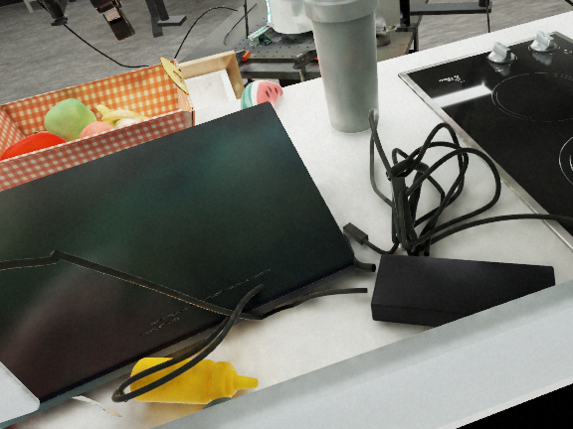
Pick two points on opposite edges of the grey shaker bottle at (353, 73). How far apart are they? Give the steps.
Real size ~ 7.6 cm
Edges: (321, 78), (376, 70)
Size in the image = sqrt((376 - 321)**2 + (78 - 70)**2) = 56 px
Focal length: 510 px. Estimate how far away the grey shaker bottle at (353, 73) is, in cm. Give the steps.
Depth = focal length * real size / size in the image = 510 * 7.6 / 56 = 69.2 cm
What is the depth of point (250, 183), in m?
0.556
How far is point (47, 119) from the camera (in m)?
0.685
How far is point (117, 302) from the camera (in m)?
0.485
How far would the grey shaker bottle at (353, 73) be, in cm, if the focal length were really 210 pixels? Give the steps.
Depth = focal length * real size / size in the image = 210 * 7.6 / 56 = 28.5 cm
